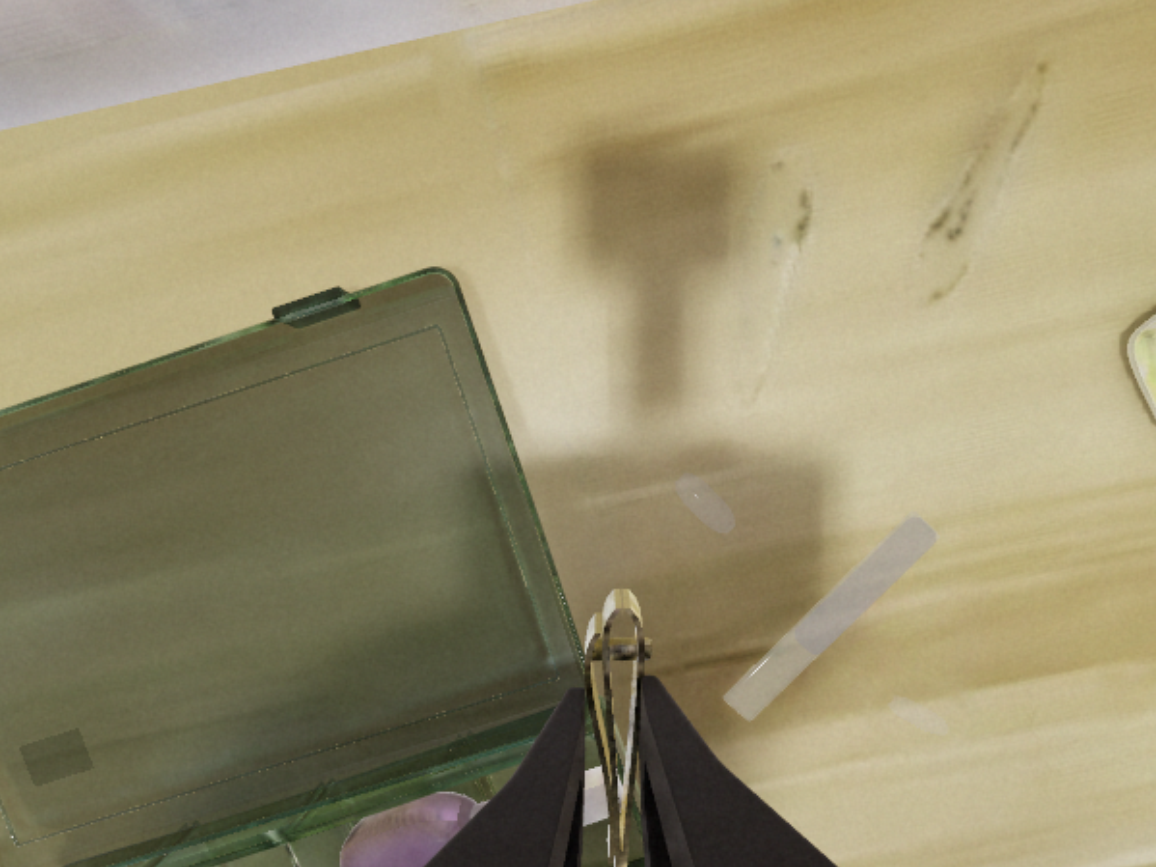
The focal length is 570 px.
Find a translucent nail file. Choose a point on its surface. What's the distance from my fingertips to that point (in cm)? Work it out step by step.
Where the fingertips would meet: pixel (611, 707), depth ≈ 11.0 cm
Translucent nail file: pixel (853, 599), depth ≈ 18.1 cm
Ahead = object depth - fingertip depth = 18.1 - 11.0 = 7.1 cm
Right of the fingertips ≈ 7.6 cm
Down from the fingertips ≈ -0.8 cm
Distance = sqrt(ahead^2 + right^2 + down^2) = sqrt(7.1^2 + 7.6^2 + (-0.8)^2) = 10.4 cm
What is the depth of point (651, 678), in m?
0.103
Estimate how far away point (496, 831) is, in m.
0.063
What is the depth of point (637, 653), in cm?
10.3
